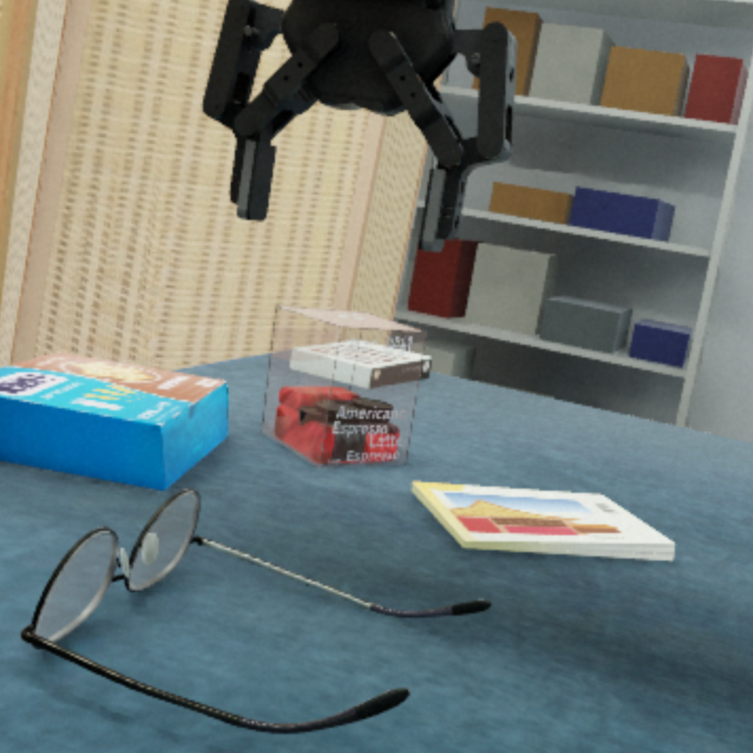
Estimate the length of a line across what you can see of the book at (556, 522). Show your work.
Physical span ~ 14.8 cm
Opposite edges: (434, 514), (655, 529)
Span in the image = sqrt((655 - 434)**2 + (529 - 514)**2) = 222 px
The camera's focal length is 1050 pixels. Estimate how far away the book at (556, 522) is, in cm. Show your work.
Distance = focal length * physical span / span in the image = 1050 * 14.8 / 222 = 70.0 cm
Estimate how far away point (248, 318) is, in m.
1.618
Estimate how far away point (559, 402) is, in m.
1.185
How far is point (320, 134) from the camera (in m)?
1.618
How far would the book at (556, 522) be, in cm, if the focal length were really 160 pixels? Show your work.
Distance = focal length * physical span / span in the image = 160 * 14.8 / 222 = 10.7 cm
